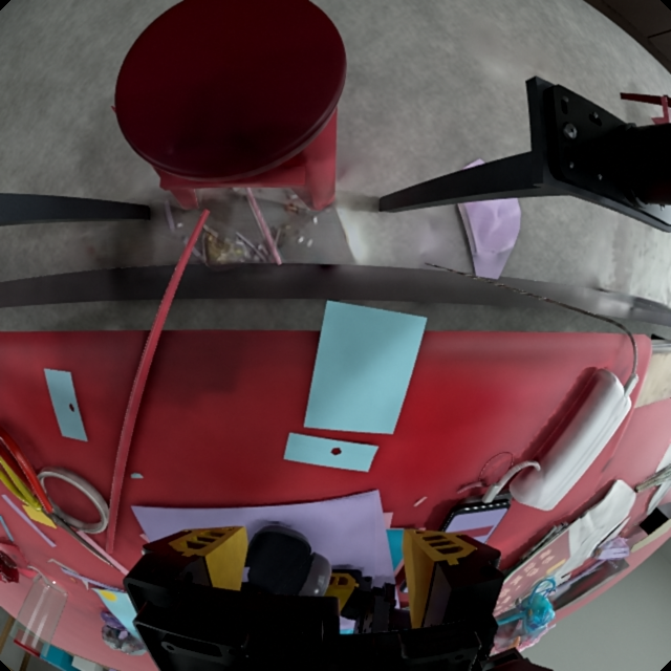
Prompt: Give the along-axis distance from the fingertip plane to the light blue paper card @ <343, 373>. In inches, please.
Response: approx. 1.9in

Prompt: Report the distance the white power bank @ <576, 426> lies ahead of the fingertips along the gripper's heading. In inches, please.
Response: approx. 3.0in

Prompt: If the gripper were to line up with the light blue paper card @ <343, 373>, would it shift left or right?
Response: right

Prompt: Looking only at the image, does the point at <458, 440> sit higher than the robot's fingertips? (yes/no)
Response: yes

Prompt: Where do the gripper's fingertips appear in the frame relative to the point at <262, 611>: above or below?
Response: above

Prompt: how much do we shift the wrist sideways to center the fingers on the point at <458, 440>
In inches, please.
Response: 4.1in to the right

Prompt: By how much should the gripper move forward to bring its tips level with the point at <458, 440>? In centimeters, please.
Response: approx. 8.5cm

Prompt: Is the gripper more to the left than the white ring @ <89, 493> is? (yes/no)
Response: no

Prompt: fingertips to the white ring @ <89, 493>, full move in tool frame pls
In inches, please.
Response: 8.2in to the left, 1.0in down, 2.0in forward

